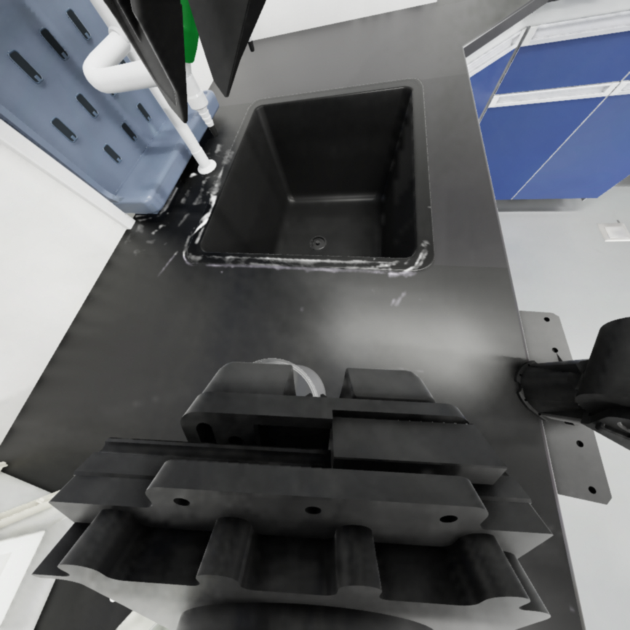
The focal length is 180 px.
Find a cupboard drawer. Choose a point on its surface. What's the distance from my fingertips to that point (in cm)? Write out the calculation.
Where the fingertips would meet: pixel (315, 399), depth: about 15.3 cm
Cupboard drawer: pixel (560, 66), depth: about 63.3 cm
Forward = object depth - fingertip depth = 63.3 - 15.3 = 48.0 cm
Right of the fingertips: about 84.3 cm
Down from the fingertips: about -92.5 cm
Distance = sqrt(forward^2 + right^2 + down^2) = sqrt(48.0^2 + 84.3^2 + (-92.5)^2) = 134.0 cm
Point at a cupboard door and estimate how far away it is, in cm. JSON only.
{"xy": [530, 115], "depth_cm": 74.9}
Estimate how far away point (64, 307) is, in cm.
34.0
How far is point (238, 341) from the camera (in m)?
0.287
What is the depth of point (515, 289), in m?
0.998
